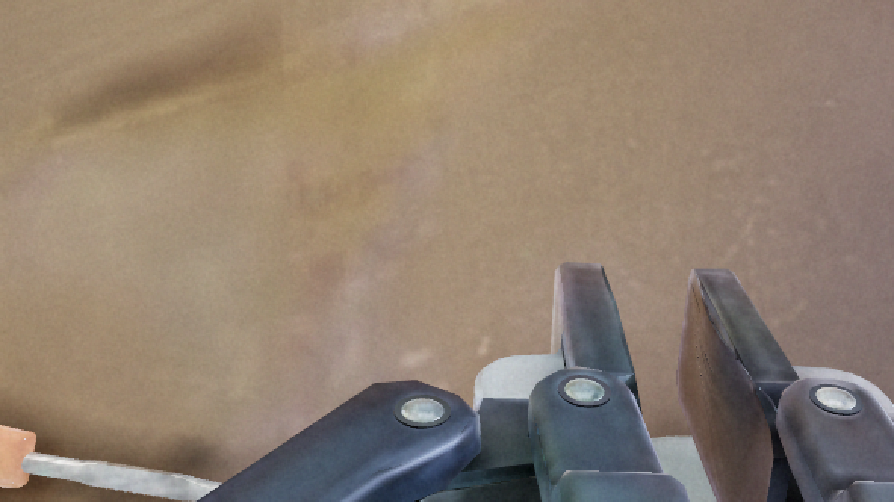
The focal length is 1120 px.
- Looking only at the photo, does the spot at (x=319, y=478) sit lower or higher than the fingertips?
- Lower
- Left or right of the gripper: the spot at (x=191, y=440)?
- Left
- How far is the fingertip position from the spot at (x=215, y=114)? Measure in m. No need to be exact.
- Approx. 0.16 m
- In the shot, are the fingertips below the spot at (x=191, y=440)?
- No
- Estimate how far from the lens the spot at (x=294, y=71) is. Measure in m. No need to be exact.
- Approx. 0.30 m
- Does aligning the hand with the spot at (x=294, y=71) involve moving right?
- No
